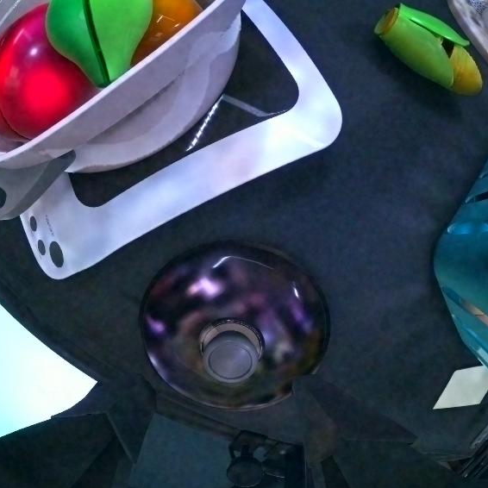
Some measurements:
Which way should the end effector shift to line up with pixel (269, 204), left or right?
right
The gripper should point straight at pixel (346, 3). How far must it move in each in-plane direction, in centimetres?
right: 8.9, up: 23.1
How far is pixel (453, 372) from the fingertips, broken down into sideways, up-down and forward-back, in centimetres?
right: 20.4, down: 7.9, forward: 6.3
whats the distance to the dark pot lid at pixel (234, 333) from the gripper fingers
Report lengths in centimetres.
4.1
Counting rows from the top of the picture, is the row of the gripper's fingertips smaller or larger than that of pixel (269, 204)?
larger
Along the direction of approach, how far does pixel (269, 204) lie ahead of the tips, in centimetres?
6.5
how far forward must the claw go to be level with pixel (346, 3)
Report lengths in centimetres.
6.9
